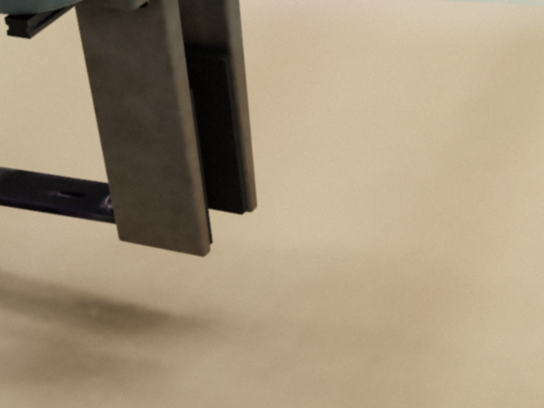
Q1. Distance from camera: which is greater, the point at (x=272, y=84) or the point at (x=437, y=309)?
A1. The point at (x=272, y=84).

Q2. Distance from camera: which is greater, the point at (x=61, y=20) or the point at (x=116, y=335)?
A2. The point at (x=61, y=20).

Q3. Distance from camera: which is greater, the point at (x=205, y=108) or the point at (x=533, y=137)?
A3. The point at (x=533, y=137).

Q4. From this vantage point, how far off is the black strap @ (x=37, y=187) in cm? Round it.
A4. Around 77 centimeters.

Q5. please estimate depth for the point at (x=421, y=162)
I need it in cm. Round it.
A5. Around 84 centimeters.

